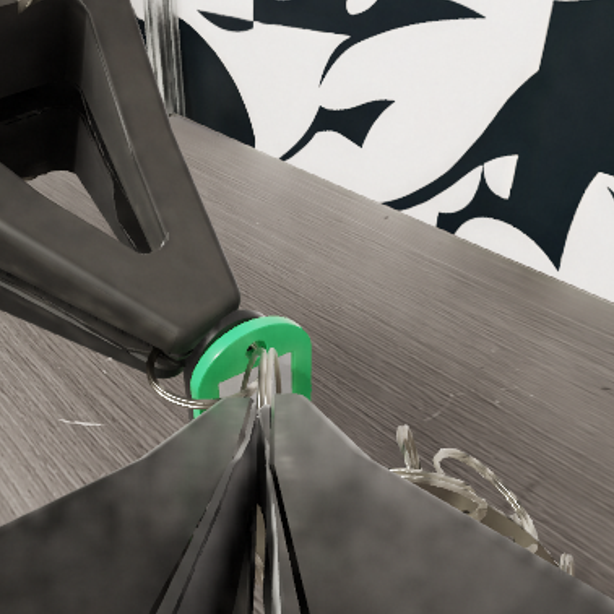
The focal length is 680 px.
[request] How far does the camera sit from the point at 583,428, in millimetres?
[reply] 362 mm
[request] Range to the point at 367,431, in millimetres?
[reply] 356 mm
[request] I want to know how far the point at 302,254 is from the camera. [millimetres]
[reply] 522 mm
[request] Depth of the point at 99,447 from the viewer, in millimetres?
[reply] 343 mm
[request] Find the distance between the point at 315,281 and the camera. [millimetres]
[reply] 487 mm
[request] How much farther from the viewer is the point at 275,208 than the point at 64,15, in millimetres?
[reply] 475 mm
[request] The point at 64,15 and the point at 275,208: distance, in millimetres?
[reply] 476 mm
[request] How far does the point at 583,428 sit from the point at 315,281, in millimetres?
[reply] 204 mm
